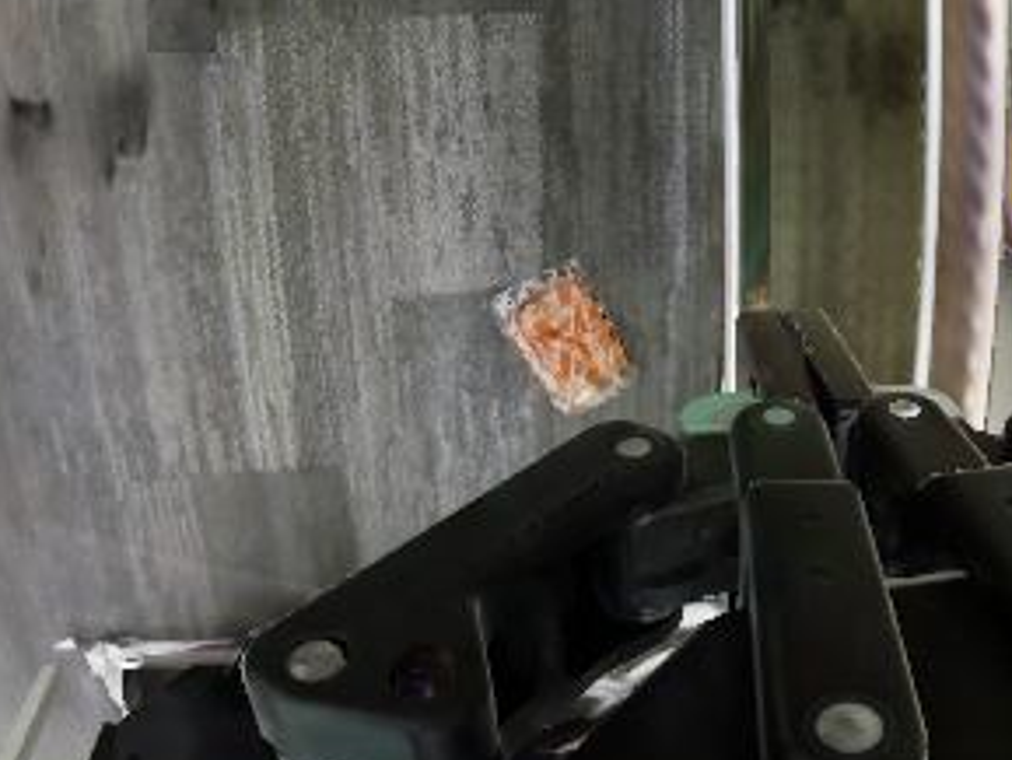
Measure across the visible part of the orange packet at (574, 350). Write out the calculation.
True size ~ 15.7 cm
Edges: (530, 276), (599, 391)
Apparent size = sqrt((599 - 530)**2 + (391 - 276)**2) = 134 px
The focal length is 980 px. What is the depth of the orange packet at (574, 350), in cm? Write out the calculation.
Distance = focal length * true size / apparent size = 980 * 15.7 / 134 = 114.8 cm
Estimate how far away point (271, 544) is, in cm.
110.9
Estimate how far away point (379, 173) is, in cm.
101.3
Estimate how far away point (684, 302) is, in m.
1.117
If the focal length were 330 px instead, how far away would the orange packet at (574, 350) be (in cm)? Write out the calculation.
Distance = focal length * true size / apparent size = 330 * 15.7 / 134 = 38.7 cm
